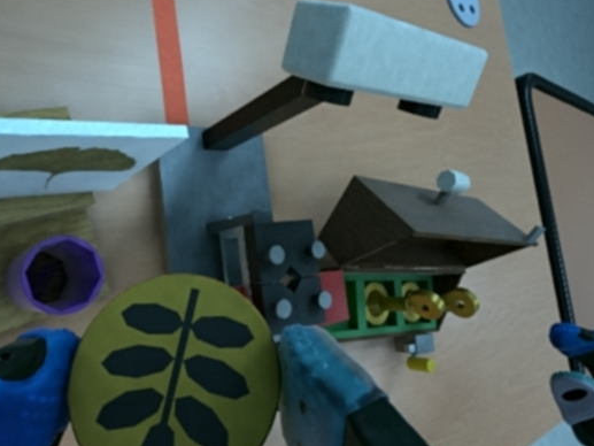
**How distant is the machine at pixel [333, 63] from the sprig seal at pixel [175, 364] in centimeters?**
13.0 cm.

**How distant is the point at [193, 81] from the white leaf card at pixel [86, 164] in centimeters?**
17.6 cm.

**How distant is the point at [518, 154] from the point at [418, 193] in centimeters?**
41.4 cm.

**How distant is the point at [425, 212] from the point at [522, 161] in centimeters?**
45.3 cm.

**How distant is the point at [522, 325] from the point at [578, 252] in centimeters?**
25.9 cm.

